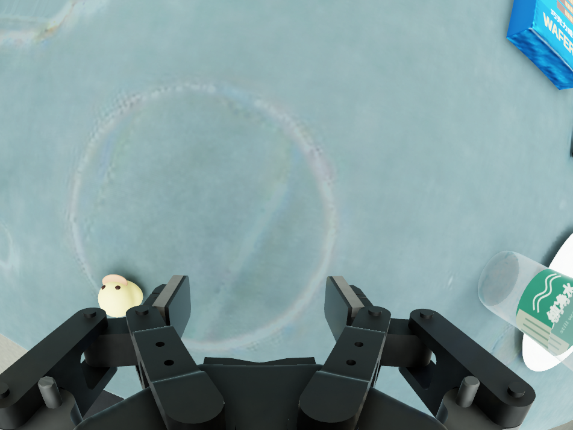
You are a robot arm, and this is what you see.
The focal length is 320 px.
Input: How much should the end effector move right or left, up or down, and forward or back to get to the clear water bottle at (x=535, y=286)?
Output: 22.1 centimeters to the right, 2.9 centimeters down, 2.8 centimeters forward.
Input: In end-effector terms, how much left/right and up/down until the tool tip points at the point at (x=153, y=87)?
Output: 7.9 centimeters to the left, 12.0 centimeters up.
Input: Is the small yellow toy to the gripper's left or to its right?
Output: Left.
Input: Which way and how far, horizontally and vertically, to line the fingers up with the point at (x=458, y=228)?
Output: 17.7 centimeters to the right, 0.6 centimeters up.
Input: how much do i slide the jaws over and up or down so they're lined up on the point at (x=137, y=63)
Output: 9.3 centimeters to the left, 14.1 centimeters up.
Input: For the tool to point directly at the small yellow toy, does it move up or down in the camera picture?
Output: Down.
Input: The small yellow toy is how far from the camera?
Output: ~21.4 centimeters.
